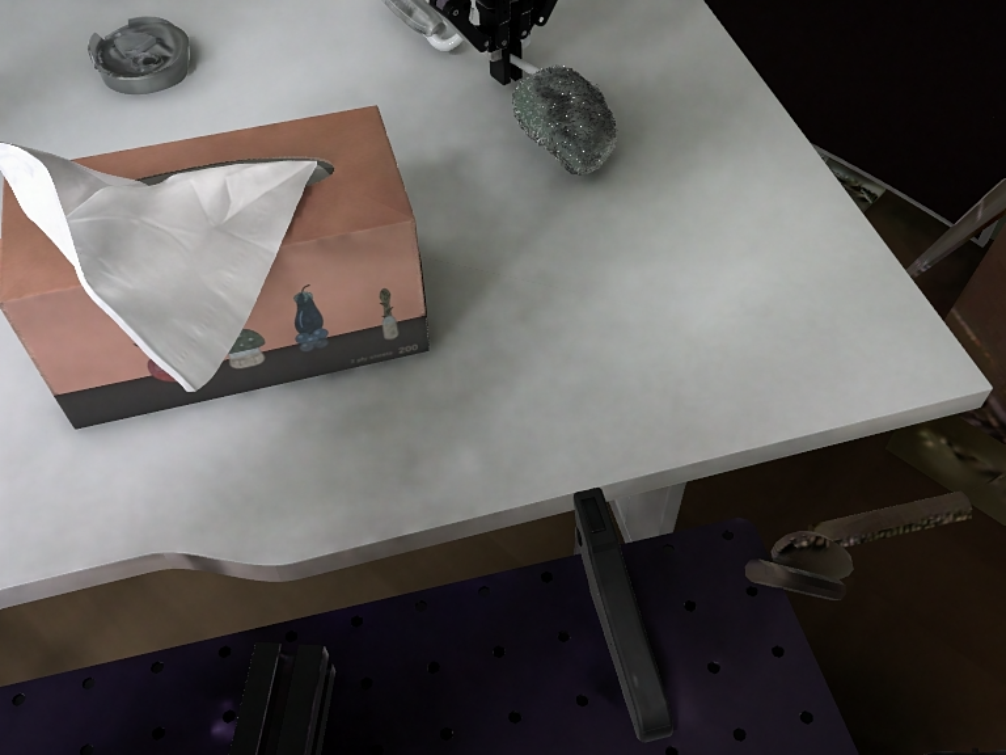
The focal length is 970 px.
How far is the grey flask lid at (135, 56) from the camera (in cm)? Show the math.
True size ~ 8.3 cm
Edges: (94, 67), (188, 43)
Apparent size = sqrt((188 - 94)**2 + (67 - 43)**2) = 97 px
Distance from the camera = focal length * true size / apparent size = 970 * 8.3 / 97 = 83.0 cm
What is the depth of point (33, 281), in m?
0.539
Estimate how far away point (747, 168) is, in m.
0.777
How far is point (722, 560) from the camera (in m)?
0.459
